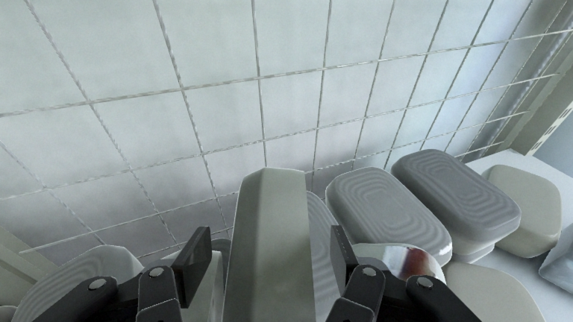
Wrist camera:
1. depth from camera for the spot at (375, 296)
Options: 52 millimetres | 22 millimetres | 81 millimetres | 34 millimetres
81 millimetres
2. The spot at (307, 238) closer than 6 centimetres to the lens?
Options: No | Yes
No
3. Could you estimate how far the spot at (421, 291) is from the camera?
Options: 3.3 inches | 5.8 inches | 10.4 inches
3.3 inches
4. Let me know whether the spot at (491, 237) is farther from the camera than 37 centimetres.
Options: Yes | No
No
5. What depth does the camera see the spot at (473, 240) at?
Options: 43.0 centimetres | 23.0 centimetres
23.0 centimetres
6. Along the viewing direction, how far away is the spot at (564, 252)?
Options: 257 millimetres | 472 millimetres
257 millimetres
